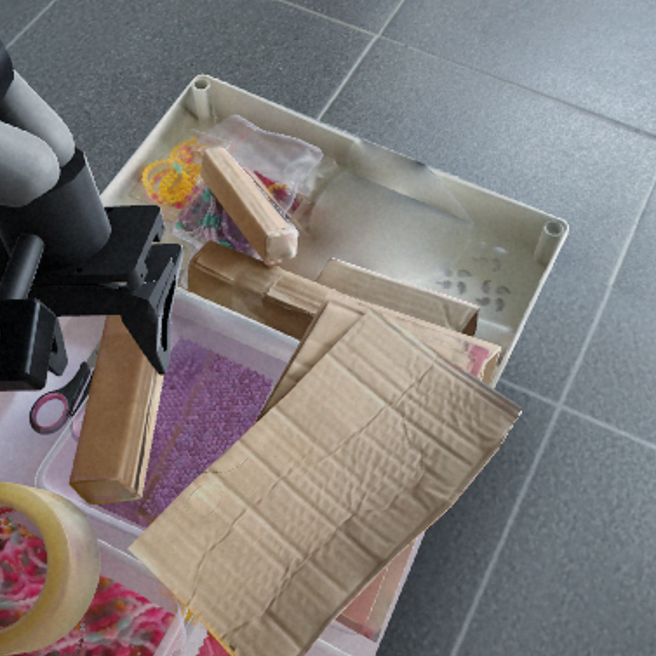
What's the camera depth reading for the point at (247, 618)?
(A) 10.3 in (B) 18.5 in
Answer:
B
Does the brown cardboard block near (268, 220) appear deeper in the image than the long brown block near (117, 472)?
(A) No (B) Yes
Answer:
B
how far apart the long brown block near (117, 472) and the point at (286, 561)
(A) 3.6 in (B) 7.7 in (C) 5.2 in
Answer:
C
